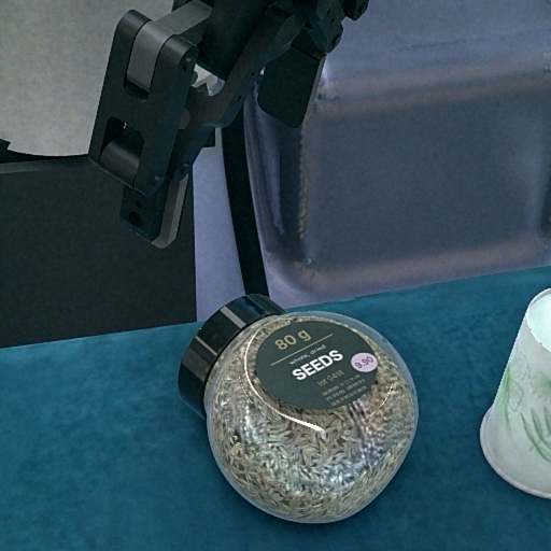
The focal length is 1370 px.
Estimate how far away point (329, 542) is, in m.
0.62
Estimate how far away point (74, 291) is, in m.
0.89
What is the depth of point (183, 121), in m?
0.83
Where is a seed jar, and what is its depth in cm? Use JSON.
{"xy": [340, 433], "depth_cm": 58.1}
